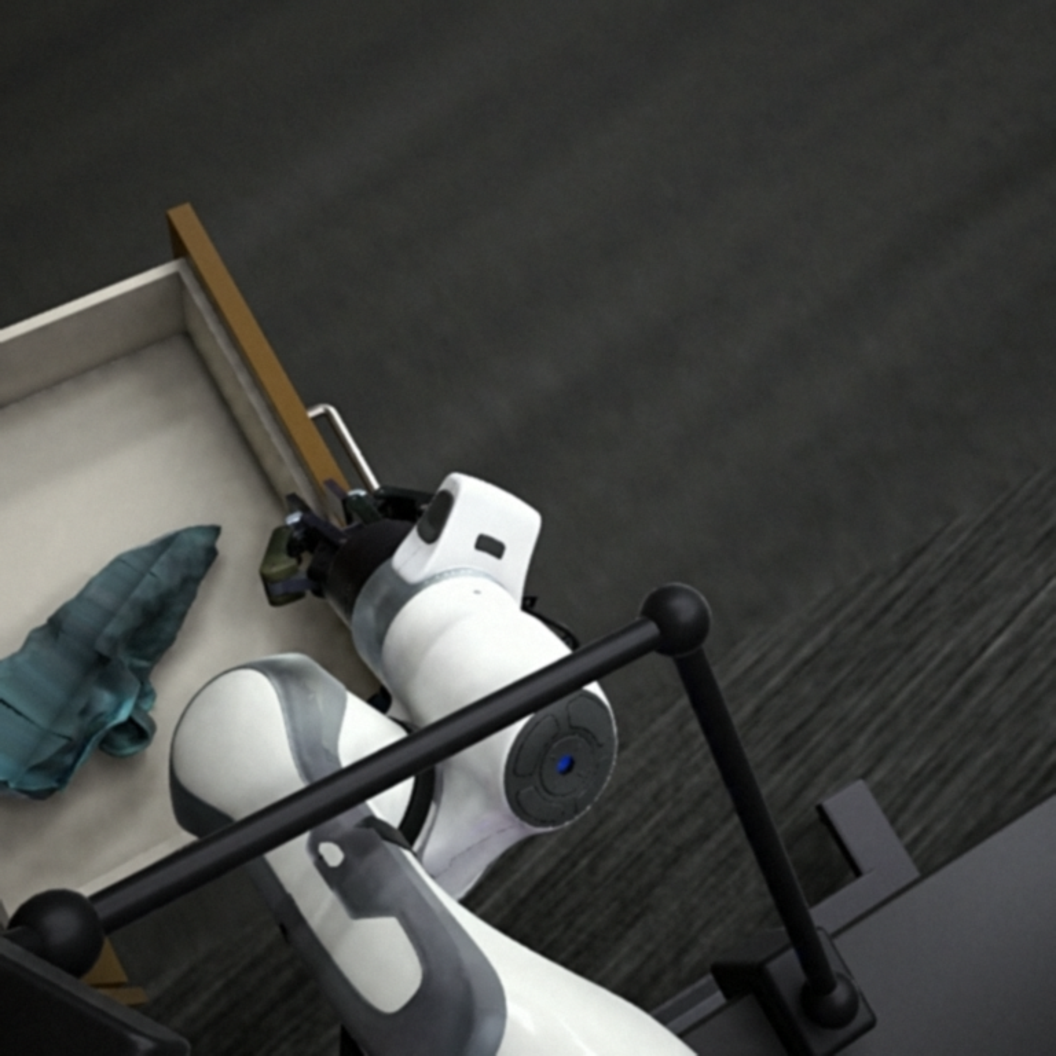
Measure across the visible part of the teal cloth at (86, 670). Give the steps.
Physical span: about 19.4 cm
Edges: (41, 800), (130, 548)
Span in pixels = sqrt((130 - 41)^2 + (800 - 548)^2) = 267 px
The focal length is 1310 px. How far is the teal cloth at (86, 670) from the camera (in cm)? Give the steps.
Distance = focal length * physical span / span in pixels = 1310 * 19.4 / 267 = 95.2 cm
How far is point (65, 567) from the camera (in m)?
1.030
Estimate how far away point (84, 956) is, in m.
0.451
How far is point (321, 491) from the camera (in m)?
0.954
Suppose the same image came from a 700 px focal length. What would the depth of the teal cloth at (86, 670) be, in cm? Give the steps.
Distance = focal length * physical span / span in pixels = 700 * 19.4 / 267 = 50.9 cm
